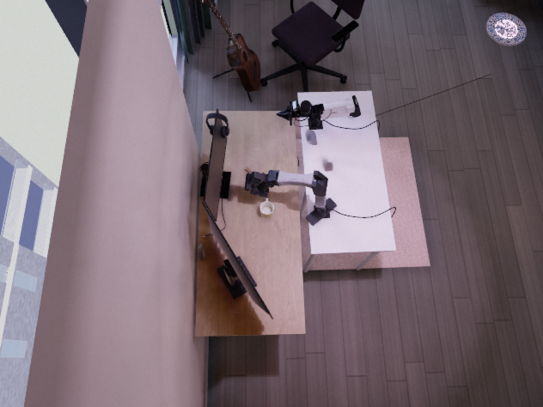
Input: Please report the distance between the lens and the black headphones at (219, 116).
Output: 2.27 metres
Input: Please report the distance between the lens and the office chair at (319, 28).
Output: 3.34 metres
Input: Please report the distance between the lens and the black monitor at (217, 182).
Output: 2.38 metres
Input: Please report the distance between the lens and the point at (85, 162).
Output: 0.87 metres
